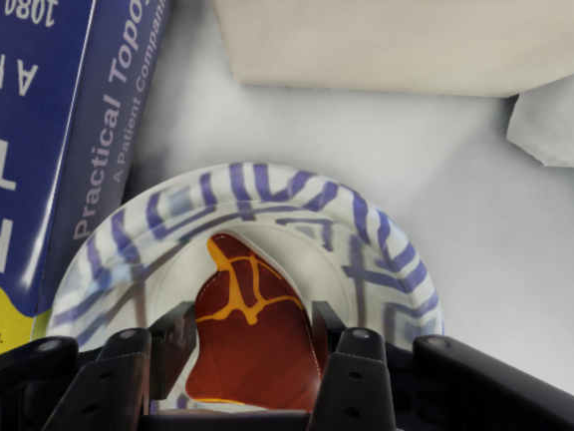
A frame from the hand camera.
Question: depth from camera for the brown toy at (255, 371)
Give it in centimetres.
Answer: 10.9 cm

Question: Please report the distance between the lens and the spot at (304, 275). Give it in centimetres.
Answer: 12.7 cm

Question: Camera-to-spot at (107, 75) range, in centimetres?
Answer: 7.9 cm

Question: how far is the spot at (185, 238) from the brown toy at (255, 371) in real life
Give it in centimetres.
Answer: 6.9 cm

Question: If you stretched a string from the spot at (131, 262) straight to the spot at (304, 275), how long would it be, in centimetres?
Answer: 8.0 cm

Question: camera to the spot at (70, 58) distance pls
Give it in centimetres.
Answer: 6.9 cm

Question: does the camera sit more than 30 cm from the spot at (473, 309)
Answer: No

